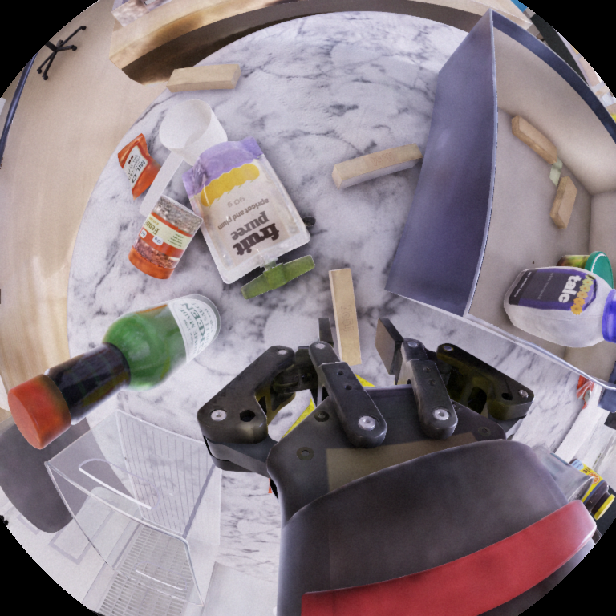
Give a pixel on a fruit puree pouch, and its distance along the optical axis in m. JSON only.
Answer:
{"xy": [243, 189], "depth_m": 0.176}

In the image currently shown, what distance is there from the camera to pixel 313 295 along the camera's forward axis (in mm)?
215

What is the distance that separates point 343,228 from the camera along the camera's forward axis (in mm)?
206

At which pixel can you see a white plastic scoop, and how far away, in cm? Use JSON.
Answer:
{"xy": [186, 127], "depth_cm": 17.6}

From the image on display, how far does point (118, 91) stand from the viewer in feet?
2.54

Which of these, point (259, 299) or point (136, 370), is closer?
point (136, 370)

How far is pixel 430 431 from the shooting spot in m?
0.07

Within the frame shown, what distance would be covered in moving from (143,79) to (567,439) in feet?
2.91

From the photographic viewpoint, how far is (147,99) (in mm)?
803

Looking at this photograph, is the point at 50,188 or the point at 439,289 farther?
the point at 50,188

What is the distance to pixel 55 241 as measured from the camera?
0.90 m

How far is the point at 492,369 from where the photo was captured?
0.317ft

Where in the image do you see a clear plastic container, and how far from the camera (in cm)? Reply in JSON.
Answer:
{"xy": [104, 474], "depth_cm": 19.4}

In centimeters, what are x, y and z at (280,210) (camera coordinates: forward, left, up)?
(18.7, 2.1, 7.5)

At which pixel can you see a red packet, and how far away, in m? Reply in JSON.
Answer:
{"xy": [140, 166], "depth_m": 0.184}

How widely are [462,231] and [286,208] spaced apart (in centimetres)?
12.8

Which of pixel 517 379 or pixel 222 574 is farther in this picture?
pixel 222 574

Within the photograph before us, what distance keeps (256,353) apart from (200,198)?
0.14 meters

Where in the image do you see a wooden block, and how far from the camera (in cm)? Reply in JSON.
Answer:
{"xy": [342, 299], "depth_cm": 18.9}

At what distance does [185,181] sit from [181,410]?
0.729 feet

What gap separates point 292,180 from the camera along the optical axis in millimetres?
199

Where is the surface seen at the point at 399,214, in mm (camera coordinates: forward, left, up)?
(204, -79, 81)

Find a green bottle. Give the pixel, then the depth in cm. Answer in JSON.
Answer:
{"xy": [151, 350], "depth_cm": 11.4}
